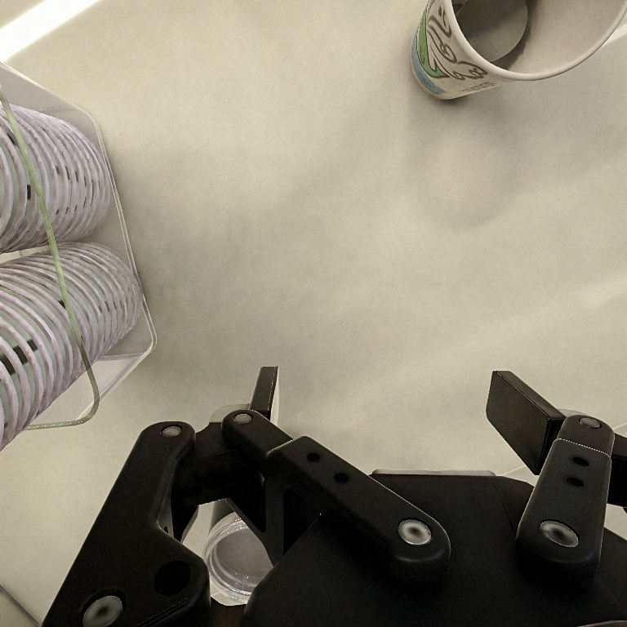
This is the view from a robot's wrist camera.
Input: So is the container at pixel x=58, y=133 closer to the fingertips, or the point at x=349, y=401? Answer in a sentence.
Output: Pretty sure it's the point at x=349, y=401.
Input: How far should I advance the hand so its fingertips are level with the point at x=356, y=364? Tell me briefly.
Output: About 172 millimetres along the axis.
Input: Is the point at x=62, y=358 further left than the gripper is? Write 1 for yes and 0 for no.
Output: 1
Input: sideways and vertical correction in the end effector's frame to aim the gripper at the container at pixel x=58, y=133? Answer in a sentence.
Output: Shift 179 millimetres to the left and 114 millimetres up.
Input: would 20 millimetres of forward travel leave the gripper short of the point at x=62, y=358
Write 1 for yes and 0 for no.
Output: 1
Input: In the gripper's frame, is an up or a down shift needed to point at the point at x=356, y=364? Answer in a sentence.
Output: For pointing at the point at x=356, y=364, the required vertical shift in the tool frame is down.
